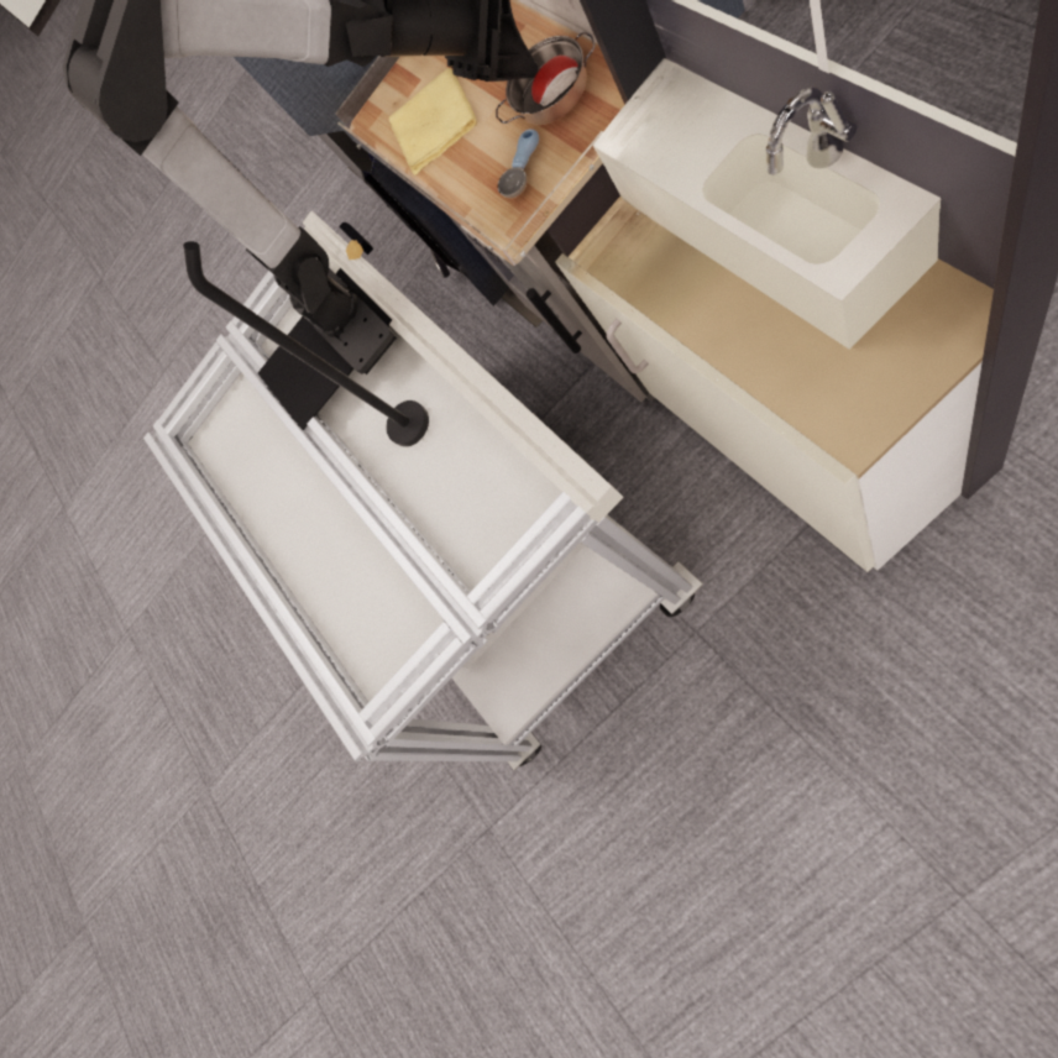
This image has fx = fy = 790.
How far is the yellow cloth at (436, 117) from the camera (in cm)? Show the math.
Physical size ≈ 10.6 cm
Edges: (400, 148), (464, 94)
Apparent size = √((464 - 400)² + (148 - 94)²) = 84 px
Depth = focal length · physical size / apparent size = 790 · 10.6 / 84 = 99.7 cm
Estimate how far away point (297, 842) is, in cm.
160.4
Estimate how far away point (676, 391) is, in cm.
111.7
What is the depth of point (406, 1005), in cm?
141.6
